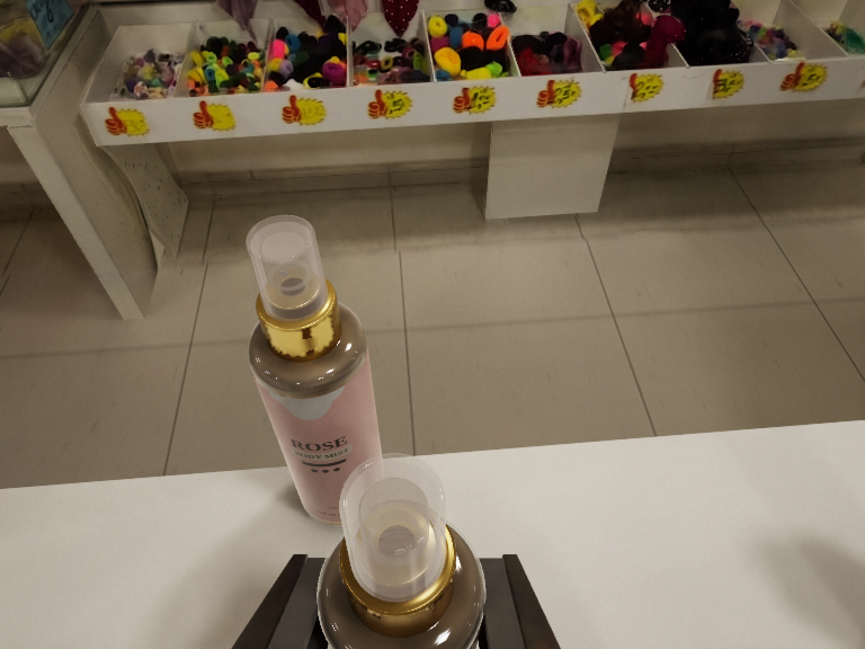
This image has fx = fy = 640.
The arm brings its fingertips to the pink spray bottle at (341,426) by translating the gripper 3 cm to the left, 3 cm up and 5 cm forward.
